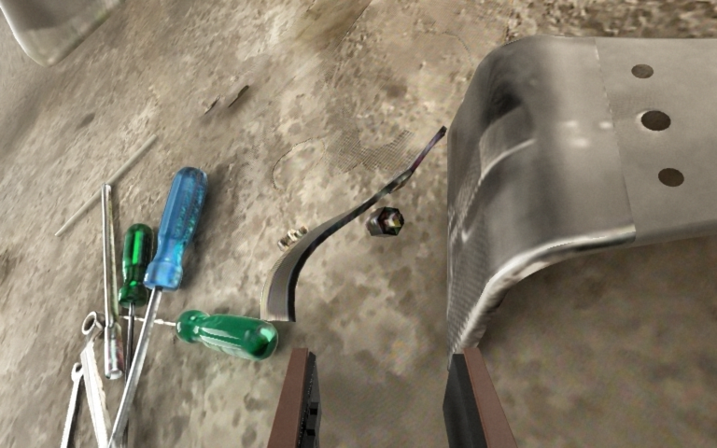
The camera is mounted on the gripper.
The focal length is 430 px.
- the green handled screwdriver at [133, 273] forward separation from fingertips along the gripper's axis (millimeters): 245
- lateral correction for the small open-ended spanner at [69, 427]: left
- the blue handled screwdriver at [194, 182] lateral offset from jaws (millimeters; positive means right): -171
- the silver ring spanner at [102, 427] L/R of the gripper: left
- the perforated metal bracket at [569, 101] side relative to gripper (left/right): right
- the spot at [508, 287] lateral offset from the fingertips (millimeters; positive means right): +51
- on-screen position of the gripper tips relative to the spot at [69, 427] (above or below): above
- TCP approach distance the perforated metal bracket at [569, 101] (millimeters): 96
